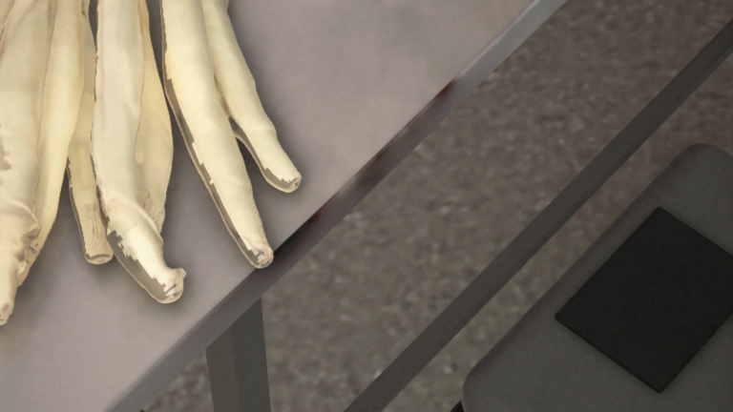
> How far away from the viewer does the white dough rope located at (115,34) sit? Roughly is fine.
Its depth is about 148 cm.
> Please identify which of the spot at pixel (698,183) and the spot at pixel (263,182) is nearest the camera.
Pretty sure it's the spot at pixel (263,182).
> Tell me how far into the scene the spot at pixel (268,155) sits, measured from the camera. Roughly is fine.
It's 146 cm away.
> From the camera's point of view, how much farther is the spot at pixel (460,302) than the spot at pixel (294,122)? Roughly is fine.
70 cm farther.
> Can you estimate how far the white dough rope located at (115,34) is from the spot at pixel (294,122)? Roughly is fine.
Around 15 cm, point to point.
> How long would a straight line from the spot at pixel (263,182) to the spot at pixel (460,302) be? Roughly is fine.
It's about 76 cm.
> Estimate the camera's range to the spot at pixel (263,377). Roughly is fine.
179 cm or so.
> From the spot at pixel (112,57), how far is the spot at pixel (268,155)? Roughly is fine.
Somewhere around 14 cm.
